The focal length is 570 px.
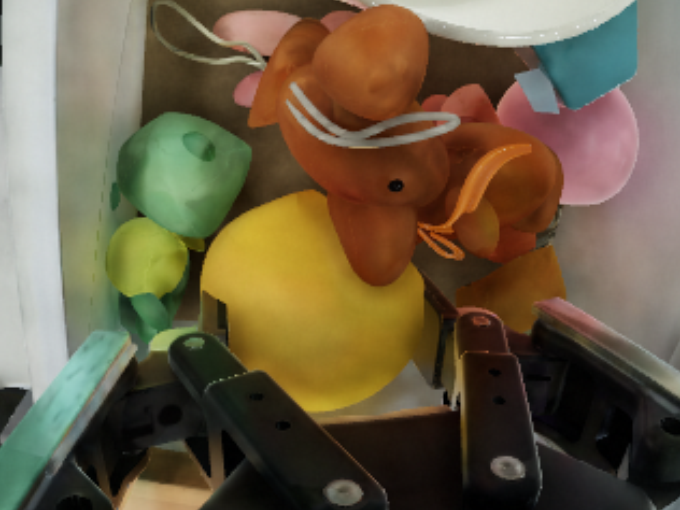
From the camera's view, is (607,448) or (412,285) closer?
(607,448)

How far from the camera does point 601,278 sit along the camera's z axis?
0.172 metres

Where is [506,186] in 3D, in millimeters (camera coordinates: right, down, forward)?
(38, -16, 127)

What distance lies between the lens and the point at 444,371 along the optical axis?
0.142 meters

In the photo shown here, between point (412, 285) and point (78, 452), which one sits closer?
point (78, 452)

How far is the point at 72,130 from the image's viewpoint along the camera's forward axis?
0.351 ft

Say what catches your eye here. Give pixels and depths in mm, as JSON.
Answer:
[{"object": "orange plush toy", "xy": [362, 171], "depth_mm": 116}, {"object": "pink toy", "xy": [263, 37], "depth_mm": 152}, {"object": "green toy", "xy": [179, 181], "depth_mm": 138}]

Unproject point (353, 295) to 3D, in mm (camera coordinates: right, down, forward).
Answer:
(3, 9, 132)

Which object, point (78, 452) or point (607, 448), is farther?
point (607, 448)

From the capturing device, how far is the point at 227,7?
0.511 feet

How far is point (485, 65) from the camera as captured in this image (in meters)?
0.181

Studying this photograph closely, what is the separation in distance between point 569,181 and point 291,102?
0.276 ft

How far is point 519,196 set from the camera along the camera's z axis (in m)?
0.128

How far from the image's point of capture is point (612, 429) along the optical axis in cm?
11.6

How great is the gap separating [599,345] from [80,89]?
124 millimetres

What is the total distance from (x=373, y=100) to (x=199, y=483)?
9.8cm

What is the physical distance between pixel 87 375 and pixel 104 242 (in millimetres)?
56

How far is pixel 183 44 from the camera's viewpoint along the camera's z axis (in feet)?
0.516
